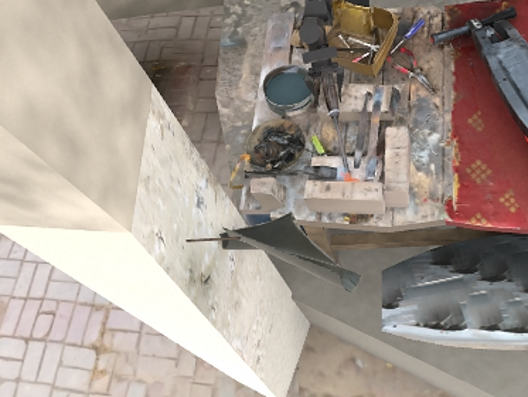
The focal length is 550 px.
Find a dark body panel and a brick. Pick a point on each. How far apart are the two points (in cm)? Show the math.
Dark body panel: at (276, 243), depth: about 137.2 cm
Brick: at (395, 149), depth: about 144.3 cm
Difference in the image plane: about 39.5 cm
Depth difference = 144.3 - 137.2 = 7.1 cm
Distance = sqrt(difference in the image plane^2 + depth difference^2) = sqrt(39.5^2 + 7.1^2) = 40.1 cm
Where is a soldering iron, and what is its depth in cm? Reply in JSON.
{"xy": [326, 81], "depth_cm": 158.3}
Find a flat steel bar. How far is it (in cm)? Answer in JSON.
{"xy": [371, 149], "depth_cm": 150.0}
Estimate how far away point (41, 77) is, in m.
0.721
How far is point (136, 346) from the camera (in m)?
2.715
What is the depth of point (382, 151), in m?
1.552
